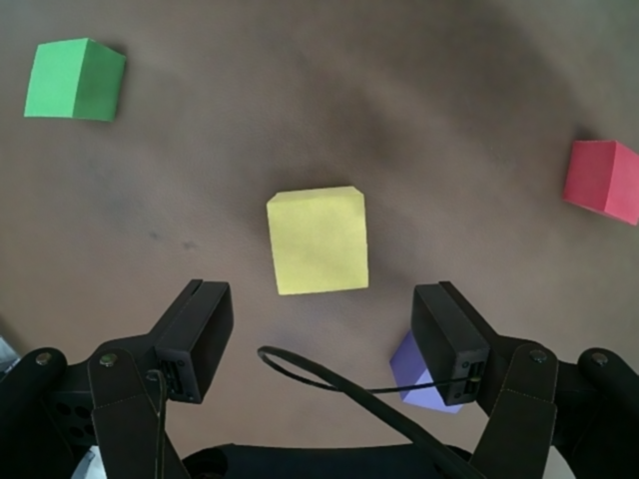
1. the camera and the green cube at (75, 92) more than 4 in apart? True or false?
true
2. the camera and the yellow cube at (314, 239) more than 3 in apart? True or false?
true
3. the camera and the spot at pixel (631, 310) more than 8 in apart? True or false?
true
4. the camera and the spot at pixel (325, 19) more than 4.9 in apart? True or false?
true
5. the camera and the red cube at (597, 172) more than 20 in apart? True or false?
false
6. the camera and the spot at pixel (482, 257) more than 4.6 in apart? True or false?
true
